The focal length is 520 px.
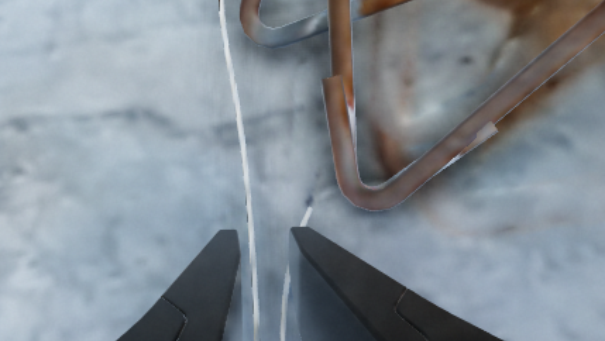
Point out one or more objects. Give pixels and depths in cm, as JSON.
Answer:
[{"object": "rusty triangular stirrup", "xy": [344, 119], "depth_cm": 13.2}]

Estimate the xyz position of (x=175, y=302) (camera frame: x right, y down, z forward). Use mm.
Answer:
(-19, 19, 74)

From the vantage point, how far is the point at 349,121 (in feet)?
0.44

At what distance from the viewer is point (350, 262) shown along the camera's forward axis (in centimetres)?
9.1

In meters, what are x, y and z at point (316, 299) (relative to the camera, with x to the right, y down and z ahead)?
(0.002, 0.022, 0.090)

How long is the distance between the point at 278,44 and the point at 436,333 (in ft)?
0.30

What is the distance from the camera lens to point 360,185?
0.443 feet

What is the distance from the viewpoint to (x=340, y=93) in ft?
0.43

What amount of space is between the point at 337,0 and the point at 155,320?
0.296 feet

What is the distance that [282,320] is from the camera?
0.423 ft

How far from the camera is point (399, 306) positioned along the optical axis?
76mm

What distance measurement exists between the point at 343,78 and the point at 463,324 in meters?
0.07

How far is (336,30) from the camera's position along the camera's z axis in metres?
0.13

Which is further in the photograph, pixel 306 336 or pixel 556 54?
pixel 556 54

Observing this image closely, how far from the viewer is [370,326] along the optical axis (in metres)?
0.07

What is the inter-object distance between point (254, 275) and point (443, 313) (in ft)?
0.21
